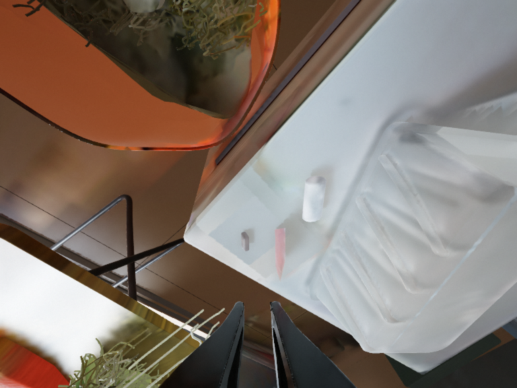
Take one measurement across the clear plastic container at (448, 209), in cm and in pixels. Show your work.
True size ≈ 23.1 cm
Endpoints: (379, 352), (486, 132)
Apparent size = sqrt((486 - 379)^2 + (352 - 132)^2) = 245 px
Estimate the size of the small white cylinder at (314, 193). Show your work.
True size ≈ 4.6 cm
Endpoints: (312, 221), (316, 175)
Apparent size = sqrt((316 - 312)^2 + (221 - 175)^2) = 46 px
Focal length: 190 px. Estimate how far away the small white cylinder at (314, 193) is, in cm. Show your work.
Distance from the camera = focal length * true size / apparent size = 190 * 4.6 / 46 = 19.0 cm
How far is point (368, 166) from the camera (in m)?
0.186
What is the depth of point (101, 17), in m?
0.278
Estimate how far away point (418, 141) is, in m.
0.154
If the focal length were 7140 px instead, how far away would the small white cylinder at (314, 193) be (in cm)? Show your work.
Distance from the camera = focal length * true size / apparent size = 7140 * 4.6 / 46 = 714.0 cm
